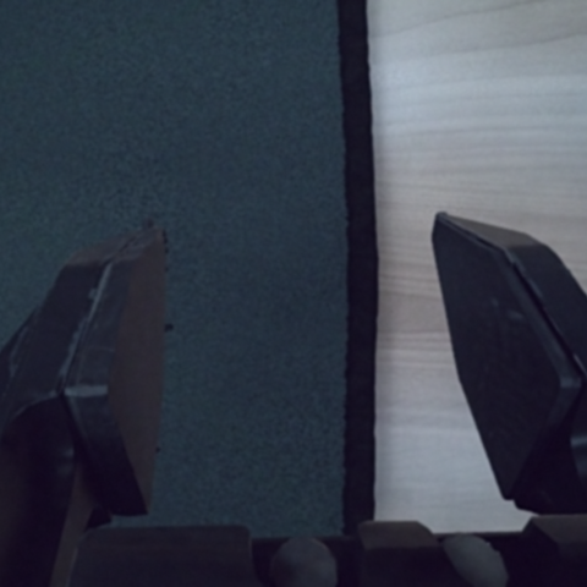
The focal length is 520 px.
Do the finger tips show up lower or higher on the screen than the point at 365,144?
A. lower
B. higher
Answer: A
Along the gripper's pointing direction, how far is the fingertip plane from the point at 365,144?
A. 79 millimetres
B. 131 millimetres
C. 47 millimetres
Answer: A
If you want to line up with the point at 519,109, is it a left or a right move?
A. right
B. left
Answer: A
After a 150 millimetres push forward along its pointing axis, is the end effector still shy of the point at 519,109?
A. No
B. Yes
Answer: A
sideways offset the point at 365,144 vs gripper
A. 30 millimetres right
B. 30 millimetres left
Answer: A
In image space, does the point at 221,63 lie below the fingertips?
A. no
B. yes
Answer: A
